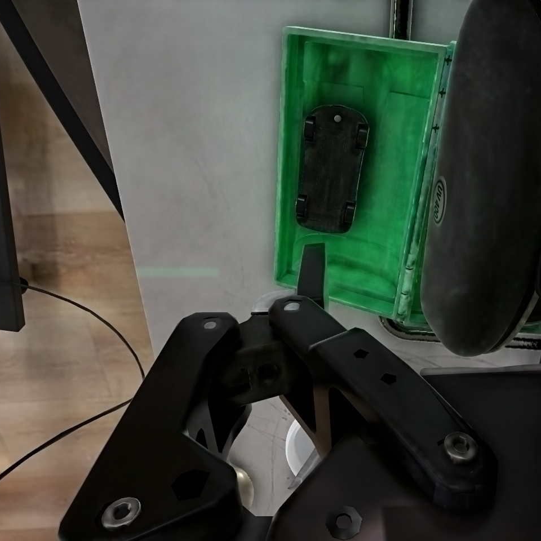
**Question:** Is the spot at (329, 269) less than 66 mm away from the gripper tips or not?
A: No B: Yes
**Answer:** A

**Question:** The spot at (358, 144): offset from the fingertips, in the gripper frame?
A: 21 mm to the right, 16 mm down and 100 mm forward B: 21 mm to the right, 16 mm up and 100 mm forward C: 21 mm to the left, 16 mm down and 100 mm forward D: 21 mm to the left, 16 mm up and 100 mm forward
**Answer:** D

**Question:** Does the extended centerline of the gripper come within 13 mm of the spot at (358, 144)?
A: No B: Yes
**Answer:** A

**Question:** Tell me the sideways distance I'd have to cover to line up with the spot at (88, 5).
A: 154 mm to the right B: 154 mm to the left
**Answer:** B

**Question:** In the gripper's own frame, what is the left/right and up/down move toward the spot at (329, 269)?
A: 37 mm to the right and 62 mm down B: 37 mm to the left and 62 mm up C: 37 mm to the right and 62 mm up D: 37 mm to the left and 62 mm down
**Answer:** D

